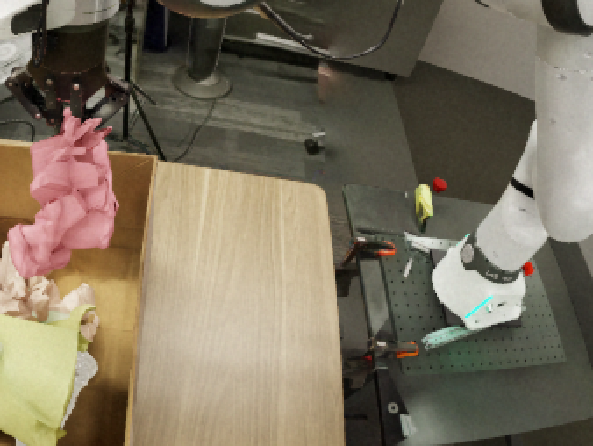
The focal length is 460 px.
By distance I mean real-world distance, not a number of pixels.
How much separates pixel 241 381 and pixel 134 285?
0.847 feet

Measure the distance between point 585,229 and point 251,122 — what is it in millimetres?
1849

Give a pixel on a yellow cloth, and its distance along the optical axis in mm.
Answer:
(16, 392), 532 mm

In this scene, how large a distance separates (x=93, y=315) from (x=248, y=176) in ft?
1.560

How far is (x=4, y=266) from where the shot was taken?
0.653 meters

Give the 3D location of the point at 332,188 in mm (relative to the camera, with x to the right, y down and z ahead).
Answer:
(165, -154, 2095)

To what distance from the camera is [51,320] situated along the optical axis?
62.6 centimetres

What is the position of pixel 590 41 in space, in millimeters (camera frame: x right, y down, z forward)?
(378, -208, 464)

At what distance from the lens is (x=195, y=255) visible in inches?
34.29

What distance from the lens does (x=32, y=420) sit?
516mm

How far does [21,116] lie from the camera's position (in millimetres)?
1822

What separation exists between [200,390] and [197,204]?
398mm

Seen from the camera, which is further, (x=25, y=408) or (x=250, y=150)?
(x=250, y=150)

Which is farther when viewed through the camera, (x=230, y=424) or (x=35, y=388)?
(x=230, y=424)

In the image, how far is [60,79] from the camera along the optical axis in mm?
380

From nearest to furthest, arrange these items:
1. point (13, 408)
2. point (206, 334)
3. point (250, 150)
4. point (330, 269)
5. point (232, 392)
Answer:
1. point (13, 408)
2. point (232, 392)
3. point (206, 334)
4. point (330, 269)
5. point (250, 150)

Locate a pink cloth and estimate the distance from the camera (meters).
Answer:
[78, 162], 0.424 meters

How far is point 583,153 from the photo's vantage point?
0.548 metres

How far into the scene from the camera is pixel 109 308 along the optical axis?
0.742 m
